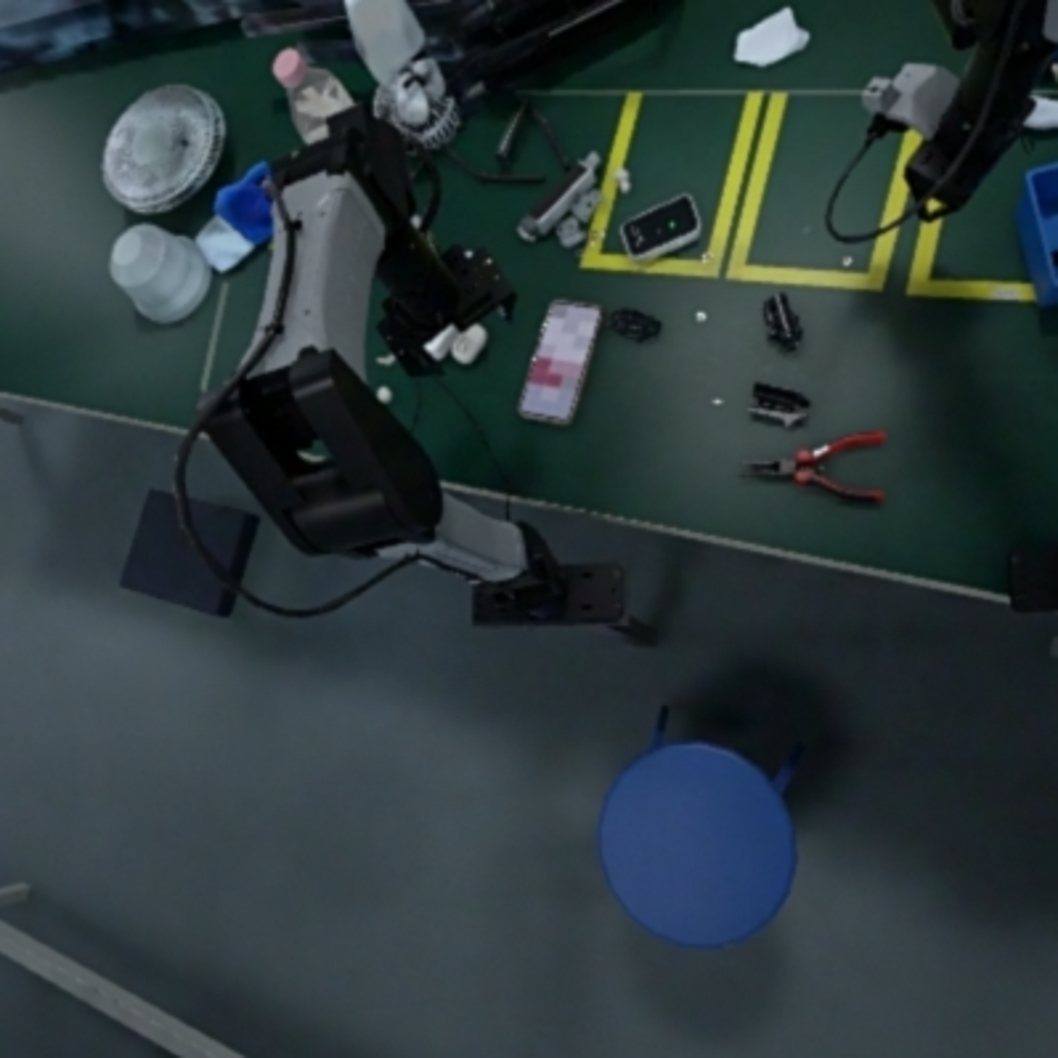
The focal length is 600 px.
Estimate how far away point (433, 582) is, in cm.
166.4
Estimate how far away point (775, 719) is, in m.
1.396
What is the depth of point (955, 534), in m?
0.681
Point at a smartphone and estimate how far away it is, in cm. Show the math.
Pixel: (555, 391)
Edge pixels: (543, 421), (579, 302)
Size in pixels = sqrt((579 - 543)^2 + (421 - 302)^2) = 124 px
Real size ≈ 17.3 cm
Distance = focal length * real size / size in pixels = 600 * 17.3 / 124 = 83.7 cm
